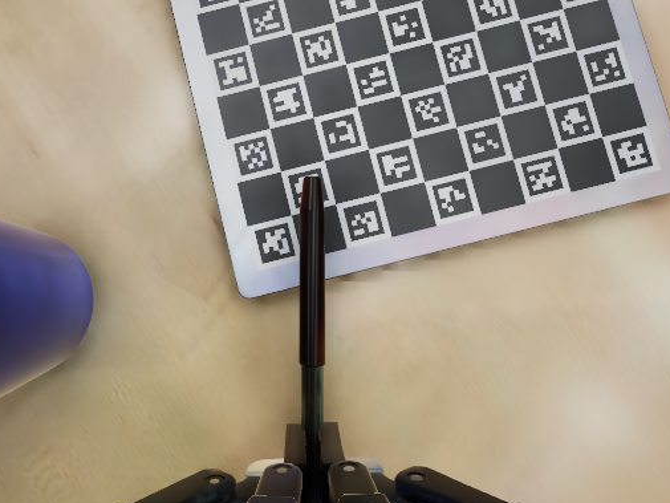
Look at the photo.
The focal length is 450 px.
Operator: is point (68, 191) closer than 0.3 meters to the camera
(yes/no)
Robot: yes
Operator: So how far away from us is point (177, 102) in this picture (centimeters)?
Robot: approx. 20.1 centimeters
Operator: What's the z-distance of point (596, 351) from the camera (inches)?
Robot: approx. 8.2 inches
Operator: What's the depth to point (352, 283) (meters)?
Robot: approx. 0.203 meters
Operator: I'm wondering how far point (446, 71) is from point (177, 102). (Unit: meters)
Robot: approx. 0.123 meters
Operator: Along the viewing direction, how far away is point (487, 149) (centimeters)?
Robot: approx. 20.0 centimeters
